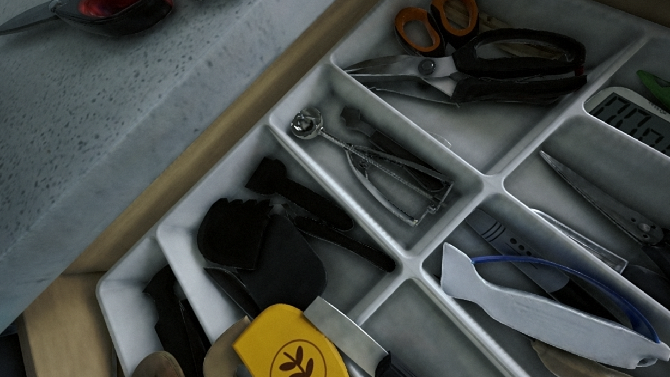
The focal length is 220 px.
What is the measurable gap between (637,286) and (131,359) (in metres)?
0.460

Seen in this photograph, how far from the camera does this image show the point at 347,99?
27.8 cm

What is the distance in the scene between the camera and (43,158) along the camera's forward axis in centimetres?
15.7

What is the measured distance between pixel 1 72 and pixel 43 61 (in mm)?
60

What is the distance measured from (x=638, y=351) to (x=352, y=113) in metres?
0.296

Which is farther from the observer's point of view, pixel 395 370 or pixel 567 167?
pixel 567 167

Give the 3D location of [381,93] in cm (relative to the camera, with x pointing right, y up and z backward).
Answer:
(5.9, 12.1, -28.0)

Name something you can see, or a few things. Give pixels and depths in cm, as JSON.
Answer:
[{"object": "black scissors", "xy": [476, 77], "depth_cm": 23.4}, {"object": "black toothed utensil", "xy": [246, 222], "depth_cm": 26.3}, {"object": "black spatulas", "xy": [303, 278], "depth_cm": 20.8}]

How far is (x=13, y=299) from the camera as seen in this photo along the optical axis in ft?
0.547

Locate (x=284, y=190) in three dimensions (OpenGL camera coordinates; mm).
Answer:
(-62, -3, -269)

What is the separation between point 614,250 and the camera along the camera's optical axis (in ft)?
0.626

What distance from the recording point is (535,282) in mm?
198

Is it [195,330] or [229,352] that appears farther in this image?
[195,330]

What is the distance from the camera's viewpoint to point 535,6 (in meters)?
0.229

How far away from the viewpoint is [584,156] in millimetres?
201

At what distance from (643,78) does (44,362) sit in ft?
2.028

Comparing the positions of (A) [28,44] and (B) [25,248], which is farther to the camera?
(A) [28,44]

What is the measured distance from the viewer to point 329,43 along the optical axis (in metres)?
0.301
